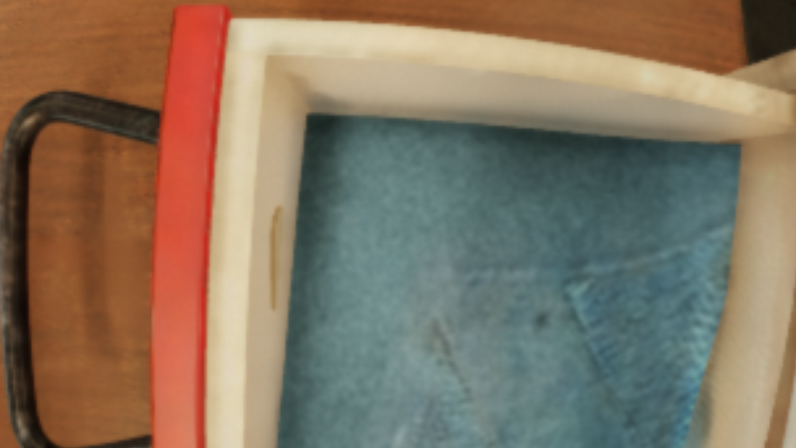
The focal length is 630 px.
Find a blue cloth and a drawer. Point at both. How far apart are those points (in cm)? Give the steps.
Blue cloth: pixel (574, 292), depth ~ 14.6 cm
Drawer: pixel (236, 82), depth ~ 9.4 cm
Offset in the image plane ~ 7.5 cm
Depth offset = 14.6 - 9.4 = 5.2 cm
Total distance = sqrt(offset in the image plane**2 + depth offset**2) = sqrt(7.5**2 + 5.2**2) = 9.1 cm
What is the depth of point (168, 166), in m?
0.094
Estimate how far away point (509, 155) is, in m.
0.147
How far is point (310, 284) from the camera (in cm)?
15.2
